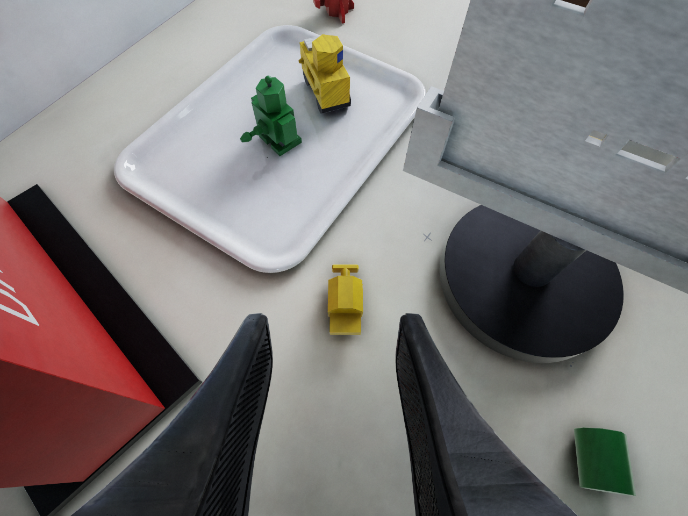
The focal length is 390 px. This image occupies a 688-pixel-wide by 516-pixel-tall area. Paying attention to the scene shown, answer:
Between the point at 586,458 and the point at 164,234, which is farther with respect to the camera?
the point at 164,234

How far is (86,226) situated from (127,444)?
18.3 centimetres

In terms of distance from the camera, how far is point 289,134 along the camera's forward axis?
337 millimetres

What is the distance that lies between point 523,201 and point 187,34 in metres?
0.417

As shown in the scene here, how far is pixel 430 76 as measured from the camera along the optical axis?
1.367ft

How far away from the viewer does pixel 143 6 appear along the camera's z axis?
0.423 m

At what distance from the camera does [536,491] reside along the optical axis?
2.91 inches

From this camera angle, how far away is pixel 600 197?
0.691ft

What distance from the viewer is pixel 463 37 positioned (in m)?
0.181

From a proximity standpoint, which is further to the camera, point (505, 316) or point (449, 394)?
point (505, 316)

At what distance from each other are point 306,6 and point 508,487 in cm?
53.2

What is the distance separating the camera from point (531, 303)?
279 mm

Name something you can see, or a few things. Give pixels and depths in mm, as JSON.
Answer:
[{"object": "green cylinder", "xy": [613, 475], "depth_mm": 224}, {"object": "stand", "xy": [497, 291], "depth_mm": 283}, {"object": "moon buggy", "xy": [327, 87], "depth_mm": 352}]

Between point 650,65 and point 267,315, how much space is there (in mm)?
255

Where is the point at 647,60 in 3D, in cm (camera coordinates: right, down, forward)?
(11.8, -7.7, 15.3)

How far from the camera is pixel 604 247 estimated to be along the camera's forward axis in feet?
0.743

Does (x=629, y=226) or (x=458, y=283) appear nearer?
(x=629, y=226)

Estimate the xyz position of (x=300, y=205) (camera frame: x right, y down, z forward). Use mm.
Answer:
(-37, -45, 335)
